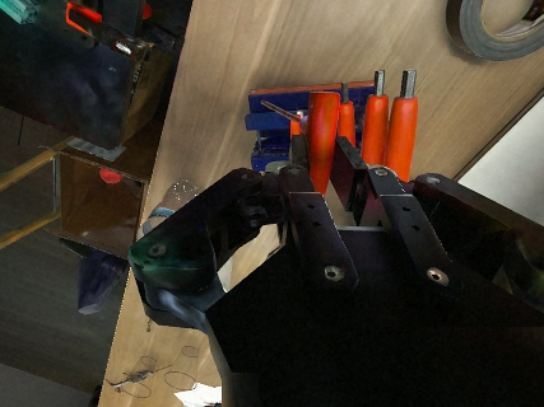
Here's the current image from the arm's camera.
Looking through the camera, the orange handled hex drivers located at (400, 141) are about 28.9 centimeters away.
Depth-wise, the spot at pixel (372, 144) exceeds the spot at pixel (152, 248) by 23.2 centimeters.
Judging by eye, the spot at pixel (254, 293) is 8.1 centimeters from the camera.
